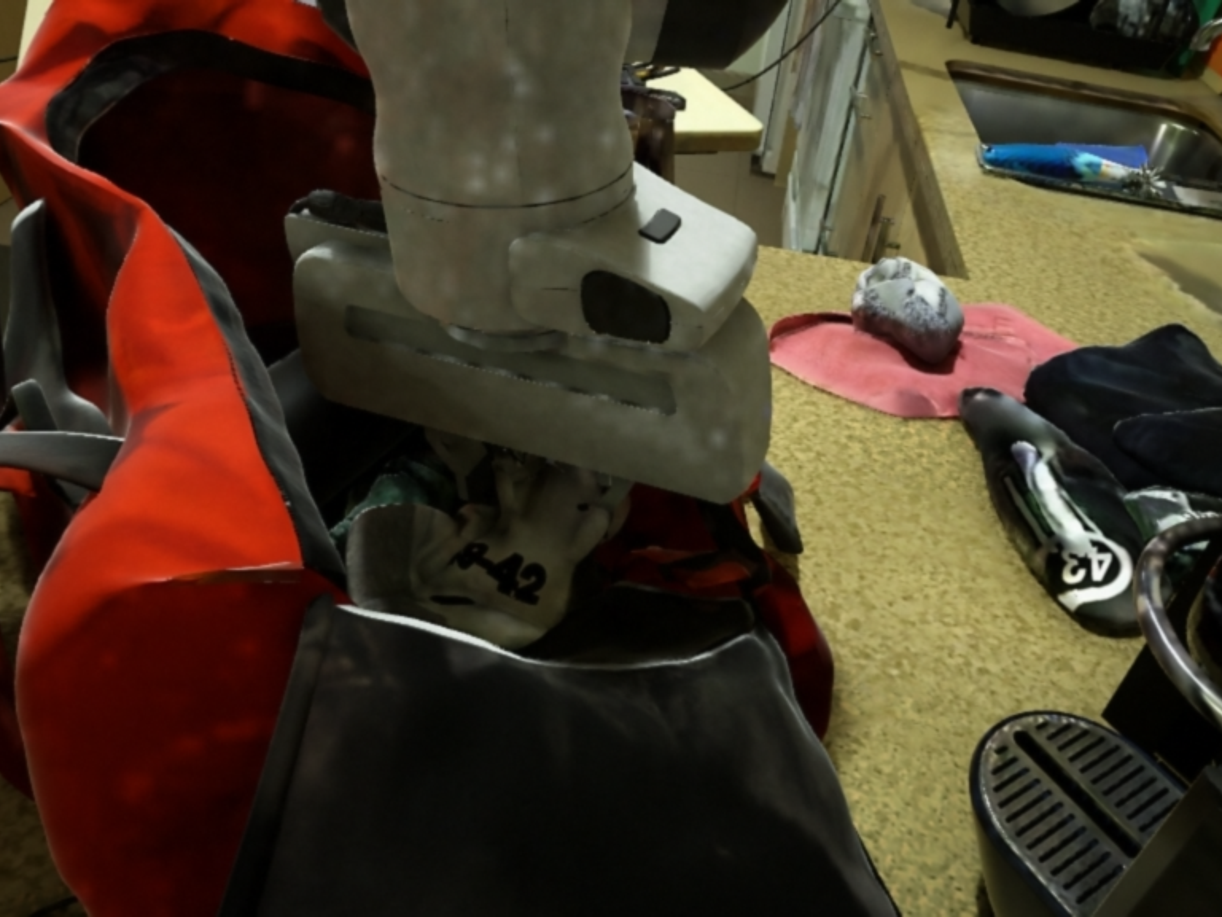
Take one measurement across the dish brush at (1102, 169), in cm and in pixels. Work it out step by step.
True size ≈ 21.2 cm
Endpoints: (989, 146), (1164, 183)
Size in the image = √((1164 - 989)² + (183 - 146)²) = 179 px
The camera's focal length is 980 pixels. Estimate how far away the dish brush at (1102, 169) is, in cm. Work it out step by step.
Distance = focal length · true size / size in the image = 980 · 21.2 / 179 = 116.1 cm
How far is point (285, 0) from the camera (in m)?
0.541
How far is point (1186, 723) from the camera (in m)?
0.446
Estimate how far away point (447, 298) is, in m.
0.334
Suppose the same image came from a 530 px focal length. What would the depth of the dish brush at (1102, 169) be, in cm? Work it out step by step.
Distance = focal length · true size / size in the image = 530 · 21.2 / 179 = 62.8 cm
